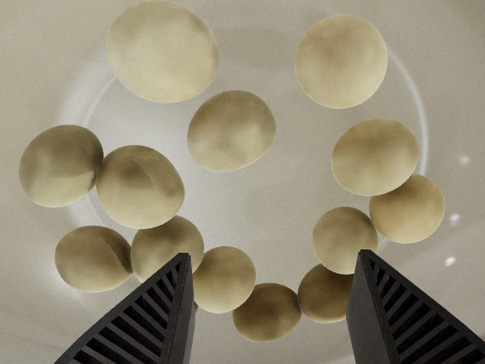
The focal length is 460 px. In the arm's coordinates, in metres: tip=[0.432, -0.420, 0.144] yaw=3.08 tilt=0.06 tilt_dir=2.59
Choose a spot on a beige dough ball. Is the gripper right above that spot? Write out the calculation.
Beige dough ball: at (334, 231)
Spot straight below the gripper: (256, 143)
Error right in the image ≈ 0.030 m
Error up in the image ≈ -0.029 m
Image right, in the arm's axes = (cos(yaw), sin(yaw)) = (cos(3.08), sin(3.08)) = (-0.998, 0.062)
Image up, in the arm's axes = (-sin(yaw), cos(yaw)) = (-0.062, -0.998)
Move = error right × image right + error up × image up = 0.030 × (-0.998, 0.062) + (-0.029) × (-0.062, -0.998) = (-0.028, 0.031) m
New position = tip + move = (0.432, -0.420) + (-0.028, 0.031) = (0.404, -0.389) m
Distance to move = √((-0.028)² + 0.031²) = 0.042 m
Lined up (within 0.02 m)? 0.042 ≥ 0.02, so no
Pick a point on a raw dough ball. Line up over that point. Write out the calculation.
Raw dough ball: at (223, 116)
Spot straight below the gripper: (256, 143)
Error right in the image ≈ -0.013 m
Error up in the image ≈ 0.025 m
Image right, in the arm's axes = (cos(yaw), sin(yaw)) = (cos(3.08), sin(3.08)) = (-0.998, 0.062)
Image up, in the arm's axes = (-sin(yaw), cos(yaw)) = (-0.062, -0.998)
Move = error right × image right + error up × image up = -0.013 × (-0.998, 0.062) + 0.025 × (-0.062, -0.998) = (0.011, -0.026) m
New position = tip + move = (0.432, -0.420) + (0.011, -0.026) = (0.443, -0.446) m
Distance to move = √(0.011² + (-0.026)²) = 0.028 m
Lined up already (within 0.02 m)? 0.028 ≥ 0.02, so no
